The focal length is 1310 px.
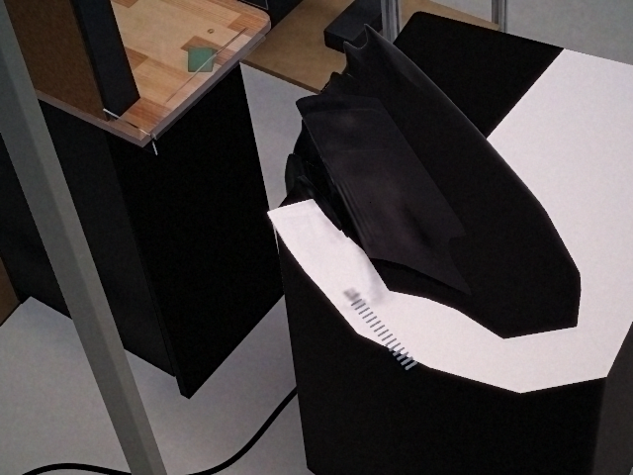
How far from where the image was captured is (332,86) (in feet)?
5.030

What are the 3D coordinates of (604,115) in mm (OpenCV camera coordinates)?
(330, -140, 1502)

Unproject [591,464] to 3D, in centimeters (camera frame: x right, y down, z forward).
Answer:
(29.8, 24.5, 141.9)

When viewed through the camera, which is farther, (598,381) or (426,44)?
(426,44)

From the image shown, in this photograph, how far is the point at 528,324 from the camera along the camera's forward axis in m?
1.298

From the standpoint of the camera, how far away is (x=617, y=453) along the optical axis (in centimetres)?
157.2

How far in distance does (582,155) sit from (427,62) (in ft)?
0.798

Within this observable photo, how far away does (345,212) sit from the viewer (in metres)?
1.414

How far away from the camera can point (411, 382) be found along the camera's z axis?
1.445 metres

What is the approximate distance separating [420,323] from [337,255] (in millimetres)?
128

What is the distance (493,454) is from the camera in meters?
1.457

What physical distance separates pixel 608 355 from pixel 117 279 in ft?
2.439

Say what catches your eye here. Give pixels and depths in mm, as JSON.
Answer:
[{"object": "black jacket", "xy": [441, 240], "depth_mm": 1360}]

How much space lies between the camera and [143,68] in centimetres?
155.9

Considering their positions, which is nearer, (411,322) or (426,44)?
(411,322)

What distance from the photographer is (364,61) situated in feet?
5.139

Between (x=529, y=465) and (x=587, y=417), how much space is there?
12.2 cm

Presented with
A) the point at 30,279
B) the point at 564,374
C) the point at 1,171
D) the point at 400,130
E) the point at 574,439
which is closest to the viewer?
the point at 564,374
